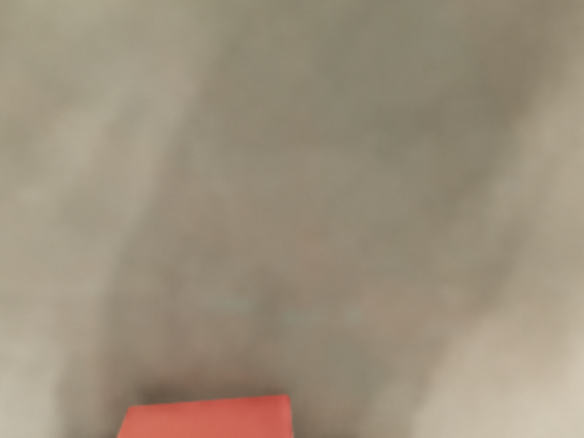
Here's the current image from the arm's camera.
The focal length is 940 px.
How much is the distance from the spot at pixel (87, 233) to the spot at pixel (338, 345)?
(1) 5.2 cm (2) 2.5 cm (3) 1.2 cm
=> (1) 5.2 cm
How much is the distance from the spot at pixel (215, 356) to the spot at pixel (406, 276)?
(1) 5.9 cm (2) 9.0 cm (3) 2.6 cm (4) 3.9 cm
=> (4) 3.9 cm
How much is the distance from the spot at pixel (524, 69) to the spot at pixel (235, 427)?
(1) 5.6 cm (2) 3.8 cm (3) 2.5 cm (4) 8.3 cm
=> (4) 8.3 cm
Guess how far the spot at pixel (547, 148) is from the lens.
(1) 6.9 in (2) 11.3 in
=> (1) 6.9 in
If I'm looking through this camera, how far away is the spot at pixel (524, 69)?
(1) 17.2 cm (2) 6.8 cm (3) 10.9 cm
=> (1) 17.2 cm
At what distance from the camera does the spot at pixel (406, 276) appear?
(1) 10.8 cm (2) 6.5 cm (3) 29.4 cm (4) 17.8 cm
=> (4) 17.8 cm
